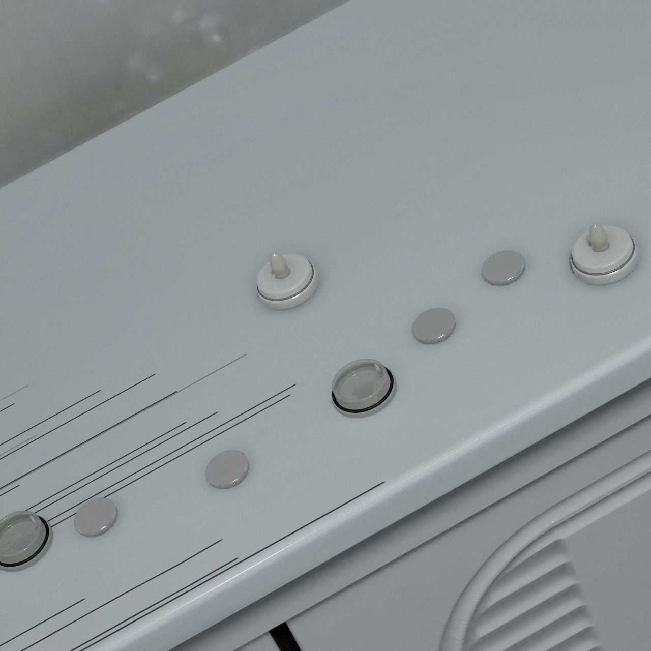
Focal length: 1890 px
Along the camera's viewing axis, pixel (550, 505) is 88.2 centimetres out.
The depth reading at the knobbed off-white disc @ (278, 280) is 88.3 centimetres.
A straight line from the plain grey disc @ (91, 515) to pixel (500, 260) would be 21.5 centimetres long.
